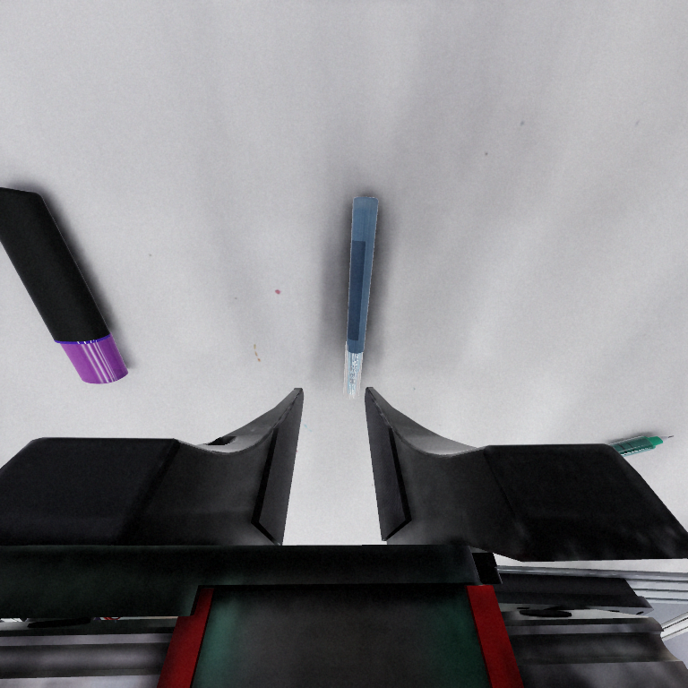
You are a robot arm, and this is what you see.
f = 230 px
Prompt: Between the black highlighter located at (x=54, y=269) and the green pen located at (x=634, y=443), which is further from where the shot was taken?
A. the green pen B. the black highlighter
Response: A. the green pen

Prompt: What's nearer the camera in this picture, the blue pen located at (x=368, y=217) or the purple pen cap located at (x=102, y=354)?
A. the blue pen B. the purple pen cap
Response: A. the blue pen

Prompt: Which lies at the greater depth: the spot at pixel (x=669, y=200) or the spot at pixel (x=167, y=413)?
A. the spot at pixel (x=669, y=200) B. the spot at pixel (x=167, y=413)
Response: B. the spot at pixel (x=167, y=413)

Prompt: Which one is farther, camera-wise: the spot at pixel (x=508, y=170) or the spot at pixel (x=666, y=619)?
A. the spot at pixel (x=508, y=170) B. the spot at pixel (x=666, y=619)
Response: B. the spot at pixel (x=666, y=619)

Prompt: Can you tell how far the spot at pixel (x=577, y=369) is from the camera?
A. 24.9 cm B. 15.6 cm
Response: B. 15.6 cm

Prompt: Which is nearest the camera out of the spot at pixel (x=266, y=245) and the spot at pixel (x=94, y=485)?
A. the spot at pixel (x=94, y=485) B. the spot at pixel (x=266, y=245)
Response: A. the spot at pixel (x=94, y=485)

